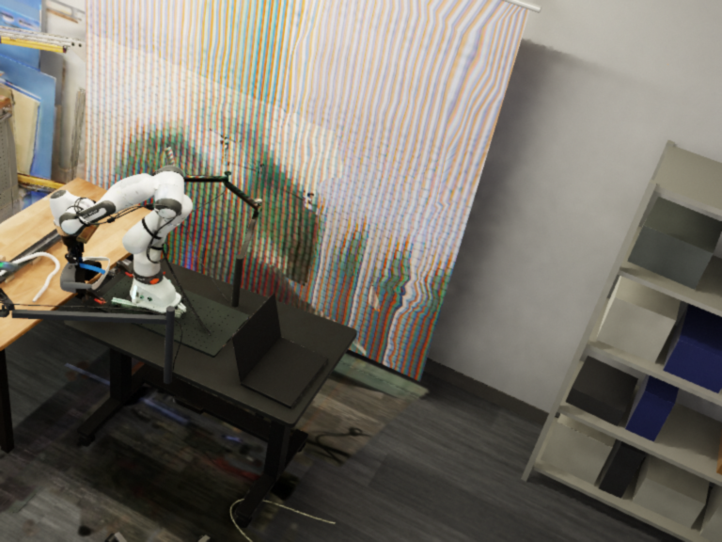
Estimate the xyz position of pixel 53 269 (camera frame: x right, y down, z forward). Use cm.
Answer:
(-140.9, -0.6, 411.4)

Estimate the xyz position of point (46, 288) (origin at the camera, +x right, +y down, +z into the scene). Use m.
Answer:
(-1.398, 0.077, 3.997)

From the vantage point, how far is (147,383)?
448.6 centimetres

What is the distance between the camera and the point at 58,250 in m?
4.22

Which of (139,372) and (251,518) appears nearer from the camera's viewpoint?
(251,518)

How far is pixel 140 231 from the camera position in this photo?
3.67 metres

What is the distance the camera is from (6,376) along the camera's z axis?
12.785 ft

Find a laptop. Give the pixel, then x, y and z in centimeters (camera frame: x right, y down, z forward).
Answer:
(255, 342), at (-43.9, 29.9, 373.1)

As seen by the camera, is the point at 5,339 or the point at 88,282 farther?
the point at 88,282

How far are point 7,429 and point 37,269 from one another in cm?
73.6

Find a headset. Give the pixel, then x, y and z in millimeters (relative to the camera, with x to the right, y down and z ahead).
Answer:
(73, 276), at (-1204, 22, 3768)

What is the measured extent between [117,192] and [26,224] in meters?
1.09

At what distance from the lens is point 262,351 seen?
149.70 inches

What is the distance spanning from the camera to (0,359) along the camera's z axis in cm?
380.9

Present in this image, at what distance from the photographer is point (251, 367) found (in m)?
3.74

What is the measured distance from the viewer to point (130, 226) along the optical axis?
175.73 inches

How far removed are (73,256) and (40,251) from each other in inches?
17.52

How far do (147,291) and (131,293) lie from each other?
109 mm

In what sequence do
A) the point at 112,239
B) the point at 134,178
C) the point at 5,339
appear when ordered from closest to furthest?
the point at 134,178, the point at 5,339, the point at 112,239

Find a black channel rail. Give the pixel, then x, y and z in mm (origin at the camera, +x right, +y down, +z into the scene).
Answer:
(39, 245), at (-1481, -119, 4146)
